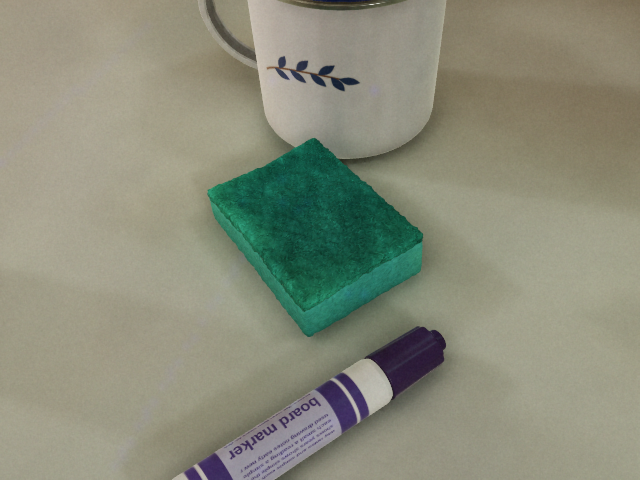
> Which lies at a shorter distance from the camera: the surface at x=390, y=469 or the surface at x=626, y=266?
surface at x=390, y=469
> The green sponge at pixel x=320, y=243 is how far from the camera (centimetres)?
29
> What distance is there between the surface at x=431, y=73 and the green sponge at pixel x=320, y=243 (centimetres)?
11
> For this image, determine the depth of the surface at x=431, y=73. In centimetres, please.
34
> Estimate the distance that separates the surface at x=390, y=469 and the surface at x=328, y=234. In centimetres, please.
9
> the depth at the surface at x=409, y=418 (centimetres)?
26
